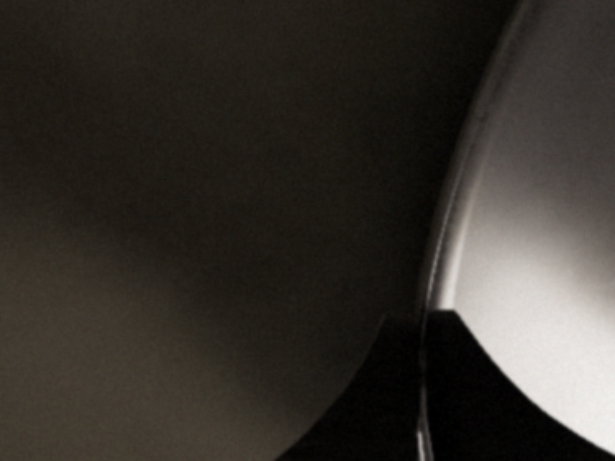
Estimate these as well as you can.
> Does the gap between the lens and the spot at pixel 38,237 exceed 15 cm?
no
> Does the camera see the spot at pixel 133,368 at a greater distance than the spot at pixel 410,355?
yes
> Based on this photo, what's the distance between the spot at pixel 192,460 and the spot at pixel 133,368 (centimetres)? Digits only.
3.0
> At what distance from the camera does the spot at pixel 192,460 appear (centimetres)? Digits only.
14.1
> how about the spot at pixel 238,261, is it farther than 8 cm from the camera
yes
